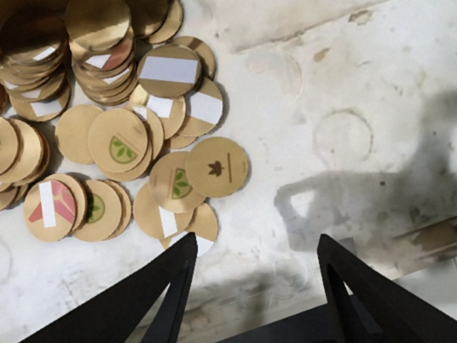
Operator: The surface at x=352, y=144 vs. the disc located at x=25, y=89 — which is nearer the gripper?
Robot: The surface at x=352, y=144, it's closer.
Operator: How much further along its pointing direction must the tool tip go to reach the level of the surface at x=377, y=107?
Robot: 11.1 cm ahead.
Operator: you need to point at the surface at x=377, y=107 - up or down in your camera picture?
Robot: Up.
Operator: The surface at x=377, y=107 sideways from the fingers: how far?
Robot: Should be 11.0 cm to the right.
